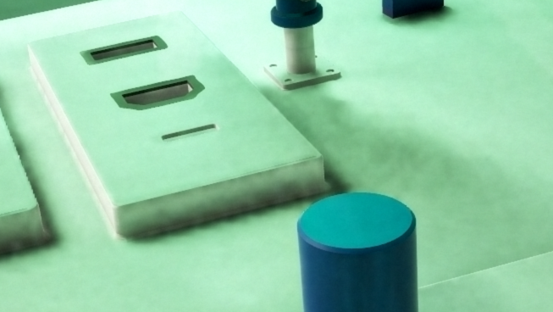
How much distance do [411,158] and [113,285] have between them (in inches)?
3.23

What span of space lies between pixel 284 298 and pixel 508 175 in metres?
0.07

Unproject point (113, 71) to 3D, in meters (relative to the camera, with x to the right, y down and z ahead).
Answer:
(-0.046, -0.024, 0.324)

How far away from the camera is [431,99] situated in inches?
12.22

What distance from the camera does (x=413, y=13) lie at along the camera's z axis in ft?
1.21

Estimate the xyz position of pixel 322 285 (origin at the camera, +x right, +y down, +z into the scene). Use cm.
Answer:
(0.6, 1.7, 15.7)

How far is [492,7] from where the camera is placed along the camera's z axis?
0.37 meters

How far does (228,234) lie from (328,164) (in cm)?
3.8

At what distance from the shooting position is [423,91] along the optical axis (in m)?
0.32

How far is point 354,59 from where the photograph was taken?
1.113 ft

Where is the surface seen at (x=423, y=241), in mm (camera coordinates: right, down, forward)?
(31, 18, 248)

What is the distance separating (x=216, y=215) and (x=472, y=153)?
2.54 inches

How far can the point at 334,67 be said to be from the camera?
0.33m

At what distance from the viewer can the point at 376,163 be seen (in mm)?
281

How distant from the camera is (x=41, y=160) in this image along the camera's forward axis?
0.973ft

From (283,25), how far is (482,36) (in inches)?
2.52

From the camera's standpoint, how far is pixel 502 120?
0.30m
